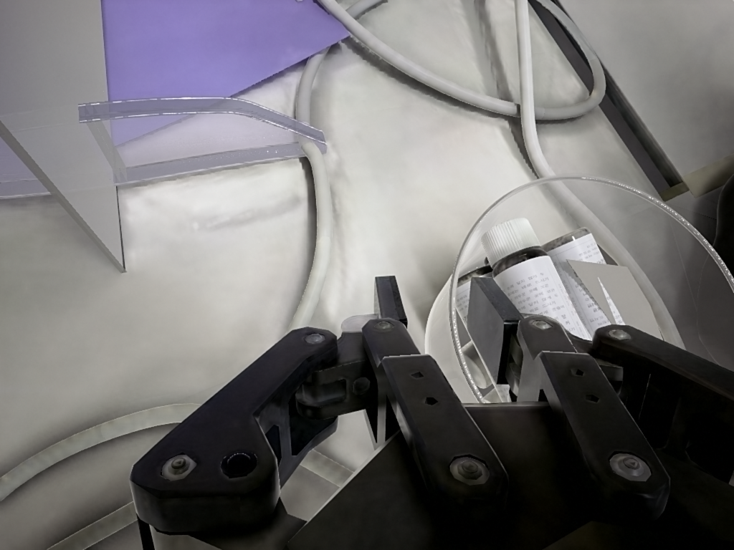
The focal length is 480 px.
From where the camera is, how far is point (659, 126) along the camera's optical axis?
29.8cm

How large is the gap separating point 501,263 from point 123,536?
192 millimetres

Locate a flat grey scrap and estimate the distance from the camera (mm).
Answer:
(633,311), 202 mm

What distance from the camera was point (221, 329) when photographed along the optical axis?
229 millimetres

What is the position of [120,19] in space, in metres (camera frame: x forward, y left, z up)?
(0.271, 0.140, 0.145)

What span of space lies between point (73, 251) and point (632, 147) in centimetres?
43.9

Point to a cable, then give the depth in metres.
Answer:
[416, 71], 0.273 metres

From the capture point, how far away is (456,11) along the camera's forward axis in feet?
1.007

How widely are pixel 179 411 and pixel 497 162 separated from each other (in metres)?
0.210

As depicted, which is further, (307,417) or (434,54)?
(434,54)

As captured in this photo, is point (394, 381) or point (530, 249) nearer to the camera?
point (394, 381)

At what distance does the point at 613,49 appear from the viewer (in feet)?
1.025

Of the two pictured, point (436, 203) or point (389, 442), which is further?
point (436, 203)

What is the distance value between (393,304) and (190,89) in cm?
19.1

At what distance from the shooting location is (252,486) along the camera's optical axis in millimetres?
75

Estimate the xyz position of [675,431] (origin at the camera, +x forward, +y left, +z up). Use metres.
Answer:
(0.111, -0.072, -0.036)

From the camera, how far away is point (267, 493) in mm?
78

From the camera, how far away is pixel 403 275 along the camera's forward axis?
0.248 m

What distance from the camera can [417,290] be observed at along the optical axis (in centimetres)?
24.6
